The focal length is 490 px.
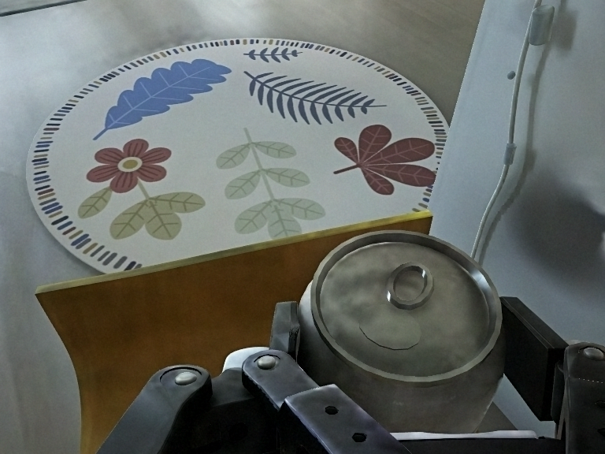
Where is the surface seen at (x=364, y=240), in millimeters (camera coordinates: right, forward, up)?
(20, 161, -4)

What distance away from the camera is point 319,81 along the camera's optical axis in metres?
2.002

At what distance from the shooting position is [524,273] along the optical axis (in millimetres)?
862

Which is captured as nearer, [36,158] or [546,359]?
[546,359]

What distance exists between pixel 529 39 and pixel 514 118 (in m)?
0.120

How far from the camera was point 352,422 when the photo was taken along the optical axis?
3.41 inches

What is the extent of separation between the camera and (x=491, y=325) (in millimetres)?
137

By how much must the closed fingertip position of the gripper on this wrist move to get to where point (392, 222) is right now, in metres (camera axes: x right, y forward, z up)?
(0.053, 0.285, 0.036)

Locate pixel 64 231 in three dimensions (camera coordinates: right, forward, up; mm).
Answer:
(-682, 1410, -12)

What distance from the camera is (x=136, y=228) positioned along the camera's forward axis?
142.1 centimetres

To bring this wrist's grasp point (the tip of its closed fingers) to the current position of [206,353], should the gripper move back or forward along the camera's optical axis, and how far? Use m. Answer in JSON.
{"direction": "forward", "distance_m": 0.311}

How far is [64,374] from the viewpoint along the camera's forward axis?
1.112m

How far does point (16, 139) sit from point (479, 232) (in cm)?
159.5

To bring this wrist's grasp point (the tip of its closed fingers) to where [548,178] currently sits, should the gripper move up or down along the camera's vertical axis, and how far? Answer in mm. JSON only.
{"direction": "up", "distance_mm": 106}

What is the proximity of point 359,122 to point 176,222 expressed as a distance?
77.7 cm

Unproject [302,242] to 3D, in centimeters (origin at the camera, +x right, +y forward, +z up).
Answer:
(0.0, 44.1, -1.4)

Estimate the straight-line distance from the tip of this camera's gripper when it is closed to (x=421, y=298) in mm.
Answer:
30

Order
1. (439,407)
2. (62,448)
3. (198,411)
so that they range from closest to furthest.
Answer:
1. (198,411)
2. (439,407)
3. (62,448)

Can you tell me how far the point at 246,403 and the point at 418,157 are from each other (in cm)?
162.5

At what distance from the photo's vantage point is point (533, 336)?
13.2 cm

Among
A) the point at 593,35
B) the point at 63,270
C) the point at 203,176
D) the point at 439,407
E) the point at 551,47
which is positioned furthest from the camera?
the point at 203,176

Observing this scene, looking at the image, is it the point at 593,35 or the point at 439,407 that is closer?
the point at 439,407

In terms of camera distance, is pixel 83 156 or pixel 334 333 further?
pixel 83 156

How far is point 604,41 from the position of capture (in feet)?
1.978

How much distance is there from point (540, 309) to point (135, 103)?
5.218 feet

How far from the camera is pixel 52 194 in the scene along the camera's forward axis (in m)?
1.519

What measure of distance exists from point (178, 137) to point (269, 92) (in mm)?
429
